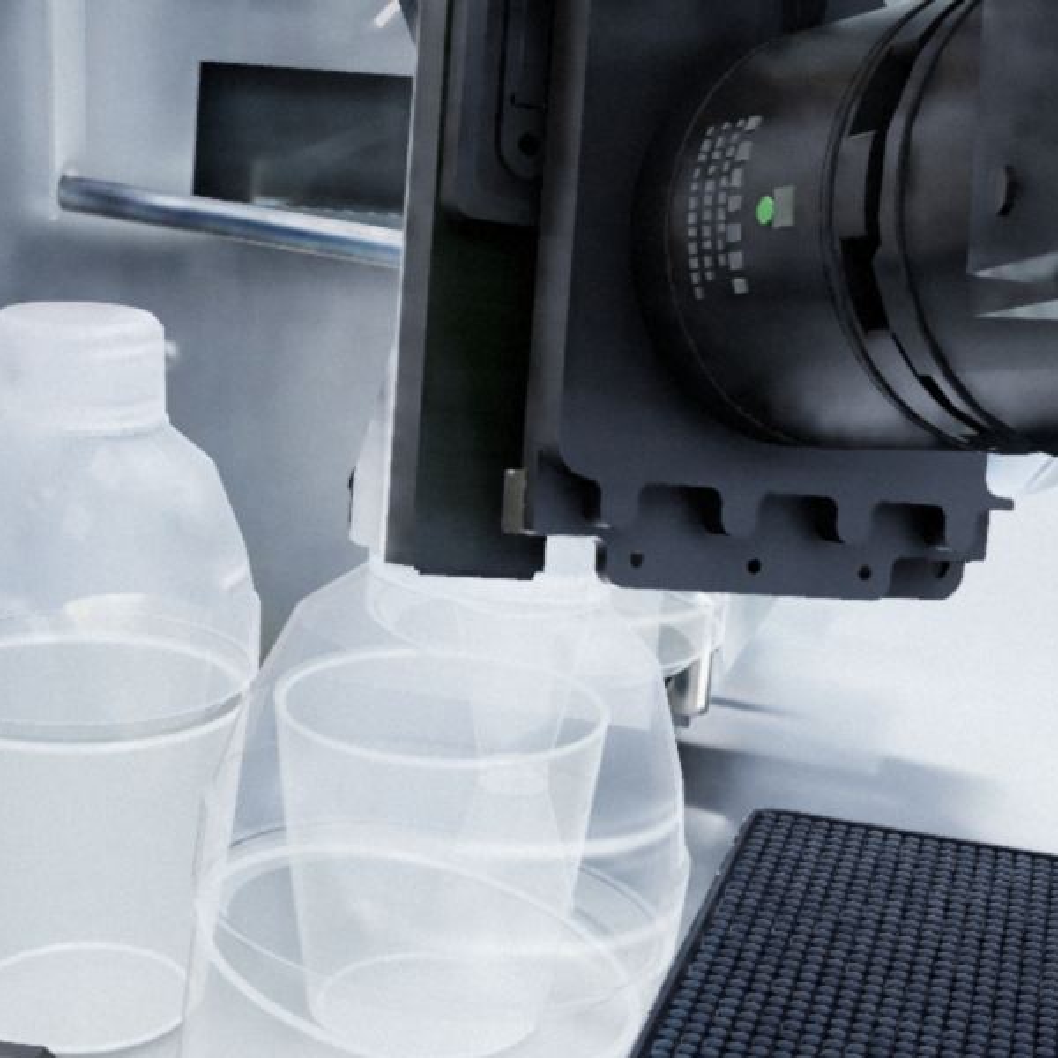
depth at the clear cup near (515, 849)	0.347 m
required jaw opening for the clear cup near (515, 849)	0.086 m
